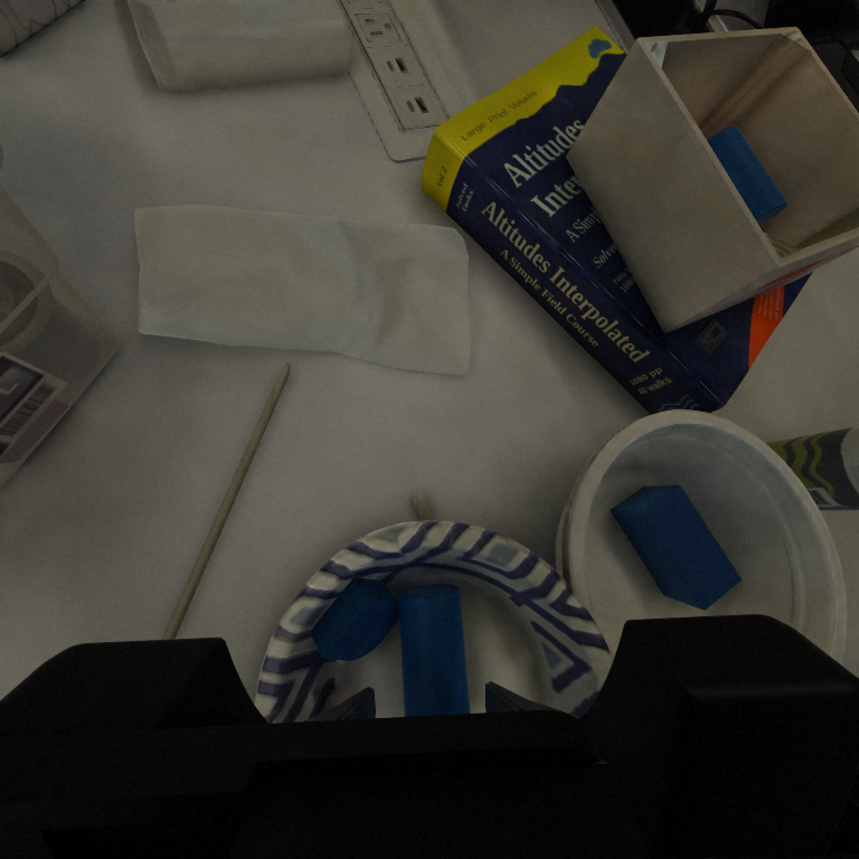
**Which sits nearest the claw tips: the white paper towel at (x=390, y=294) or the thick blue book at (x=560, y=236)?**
white paper towel

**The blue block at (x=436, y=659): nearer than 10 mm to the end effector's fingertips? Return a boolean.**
false

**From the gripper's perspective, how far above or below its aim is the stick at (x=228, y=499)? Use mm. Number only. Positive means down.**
-47

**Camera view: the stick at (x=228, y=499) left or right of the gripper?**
left

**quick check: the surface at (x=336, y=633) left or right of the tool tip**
left

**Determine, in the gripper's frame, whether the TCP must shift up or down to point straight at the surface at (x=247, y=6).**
up

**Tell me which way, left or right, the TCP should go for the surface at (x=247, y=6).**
left

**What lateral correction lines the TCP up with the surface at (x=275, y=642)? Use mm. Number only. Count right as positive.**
-64

